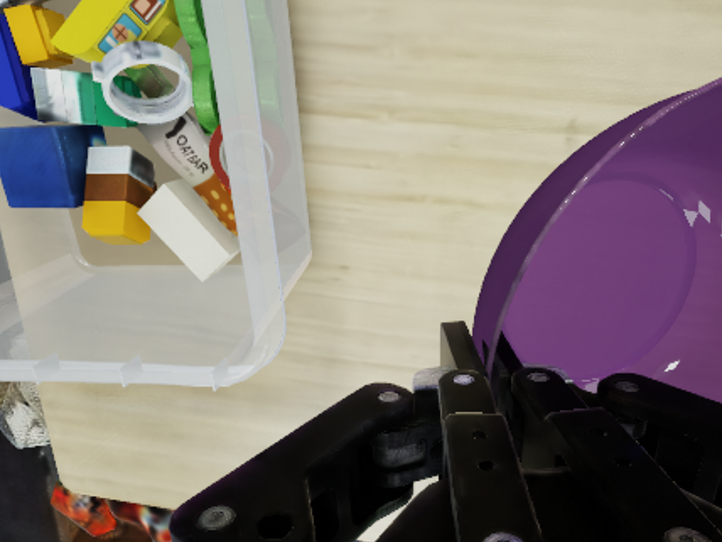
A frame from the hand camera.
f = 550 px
The white brick at (193, 245) appears at a camera distance of 39.1 cm.
From the image, the width of the white brick at (193, 245) is estimated at 4.1 cm.
The white brick at (193, 245) and the blue block at (37, 152) sit about 11.1 cm from each other.
